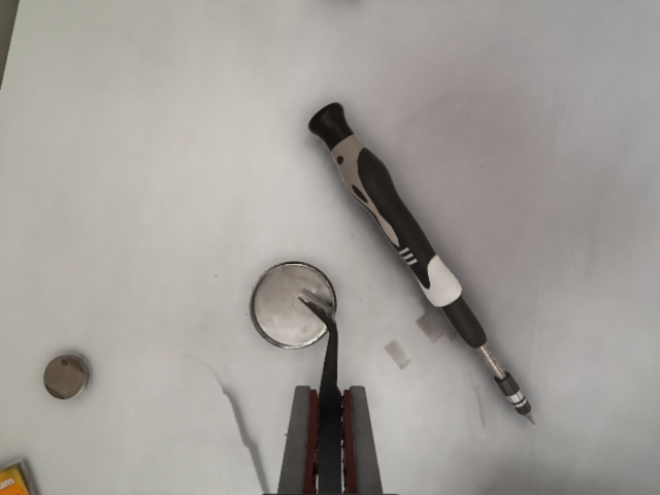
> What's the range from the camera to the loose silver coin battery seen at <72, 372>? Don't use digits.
One hundred sixty-two millimetres
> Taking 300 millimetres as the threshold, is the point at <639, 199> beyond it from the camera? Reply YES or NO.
NO
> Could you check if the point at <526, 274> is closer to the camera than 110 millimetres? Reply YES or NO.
NO
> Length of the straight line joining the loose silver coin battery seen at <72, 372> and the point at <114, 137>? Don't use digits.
One hundred eleven millimetres
